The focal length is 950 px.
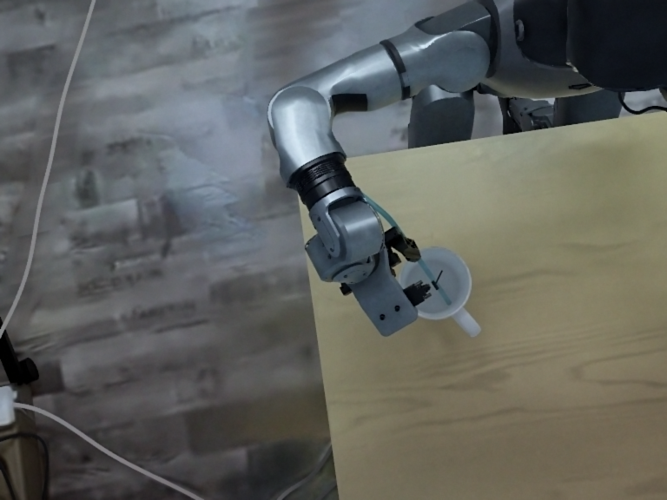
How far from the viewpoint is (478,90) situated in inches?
56.71

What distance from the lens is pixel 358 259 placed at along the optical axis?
96.0 cm

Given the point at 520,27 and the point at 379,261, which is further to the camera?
the point at 379,261

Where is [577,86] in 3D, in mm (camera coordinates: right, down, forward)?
(272, -182, 1061)

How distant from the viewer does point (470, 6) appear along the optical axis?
1036mm

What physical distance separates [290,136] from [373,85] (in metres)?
0.11

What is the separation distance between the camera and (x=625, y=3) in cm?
82.2

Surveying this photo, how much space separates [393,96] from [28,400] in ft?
4.48

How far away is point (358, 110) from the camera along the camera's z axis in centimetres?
103.2

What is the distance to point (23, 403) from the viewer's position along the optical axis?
2.04 m

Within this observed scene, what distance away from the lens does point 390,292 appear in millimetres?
1057

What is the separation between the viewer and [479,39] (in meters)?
1.01

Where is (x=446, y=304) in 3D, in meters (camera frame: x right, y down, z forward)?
(0.160, 0.077, 1.346)

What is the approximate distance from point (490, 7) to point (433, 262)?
43.0cm

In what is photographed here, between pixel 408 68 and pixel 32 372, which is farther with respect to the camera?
pixel 32 372

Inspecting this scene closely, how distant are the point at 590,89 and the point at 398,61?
24.1cm

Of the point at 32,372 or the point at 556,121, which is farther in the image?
the point at 32,372
